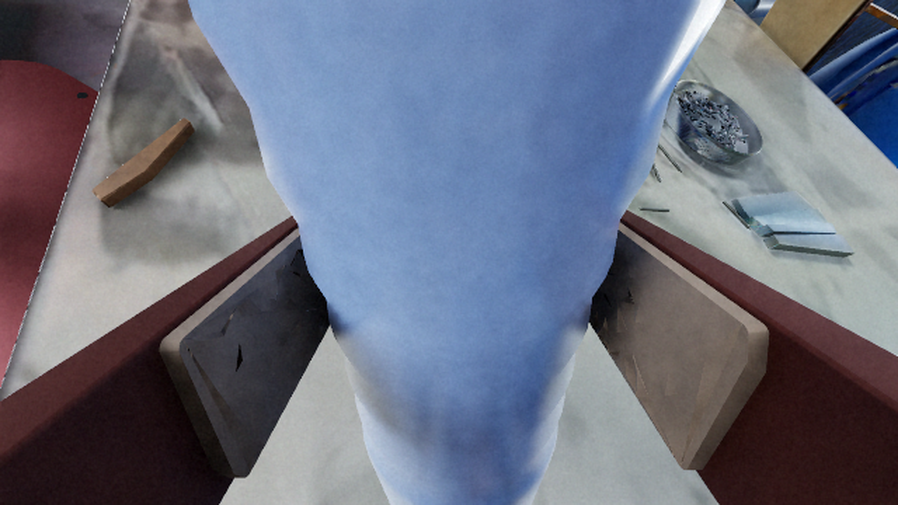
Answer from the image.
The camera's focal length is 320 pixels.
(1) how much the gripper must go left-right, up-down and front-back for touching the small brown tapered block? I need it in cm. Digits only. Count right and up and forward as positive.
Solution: -17.4, 0.1, 12.0
